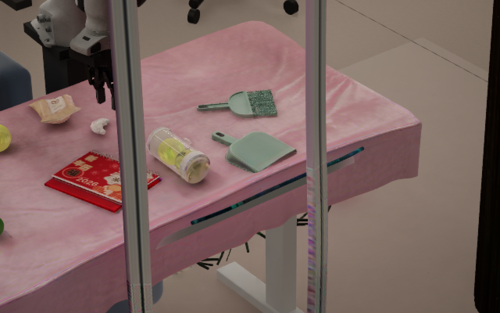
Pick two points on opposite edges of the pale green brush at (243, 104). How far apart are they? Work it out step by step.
Actual size ≈ 19.4 cm
Opposite edges: (196, 108), (274, 102)
Size in the image = √((274 - 196)² + (108 - 102)²) = 78 px
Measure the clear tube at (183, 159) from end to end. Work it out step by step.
Actual size ≈ 16.3 cm
Opposite edges: (152, 137), (206, 175)
Size in the image = √((206 - 152)² + (175 - 137)²) = 66 px
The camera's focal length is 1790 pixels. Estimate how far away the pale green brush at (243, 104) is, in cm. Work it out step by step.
Distance = focal length · actual size / size in the image = 1790 · 19.4 / 78 = 445.2 cm
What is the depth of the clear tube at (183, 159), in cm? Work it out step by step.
Distance = focal length · actual size / size in the image = 1790 · 16.3 / 66 = 442.1 cm
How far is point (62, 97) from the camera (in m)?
4.468
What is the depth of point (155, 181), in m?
4.199
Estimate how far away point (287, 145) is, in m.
4.316
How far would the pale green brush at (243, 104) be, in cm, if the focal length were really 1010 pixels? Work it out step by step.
Distance = focal length · actual size / size in the image = 1010 · 19.4 / 78 = 251.2 cm
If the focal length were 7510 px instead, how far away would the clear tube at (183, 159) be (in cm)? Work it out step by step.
Distance = focal length · actual size / size in the image = 7510 · 16.3 / 66 = 1854.7 cm
